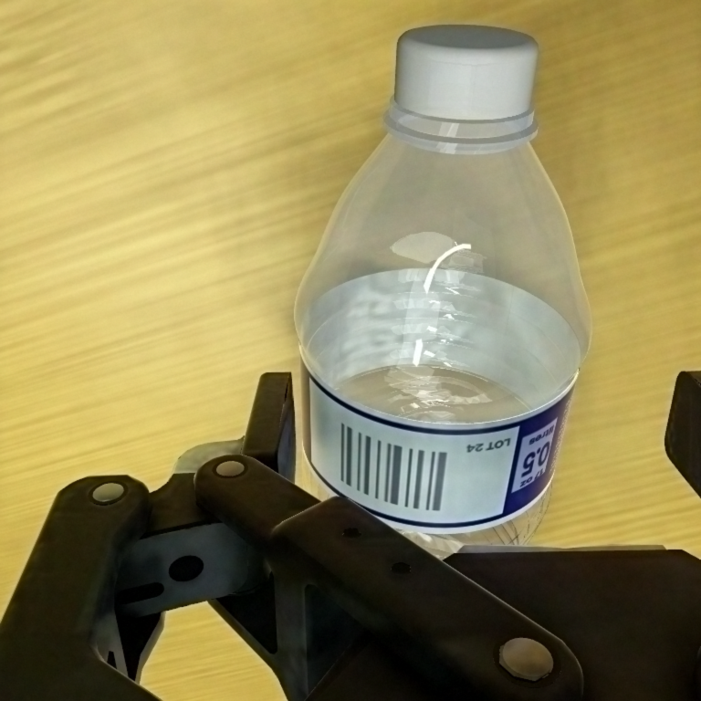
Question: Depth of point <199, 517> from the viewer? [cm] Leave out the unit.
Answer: 11.1

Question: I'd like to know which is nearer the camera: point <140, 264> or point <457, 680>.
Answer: point <457, 680>

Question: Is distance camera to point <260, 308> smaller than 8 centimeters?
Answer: No

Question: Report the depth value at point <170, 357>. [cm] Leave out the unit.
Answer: 20.7

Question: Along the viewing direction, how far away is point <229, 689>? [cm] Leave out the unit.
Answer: 30.8

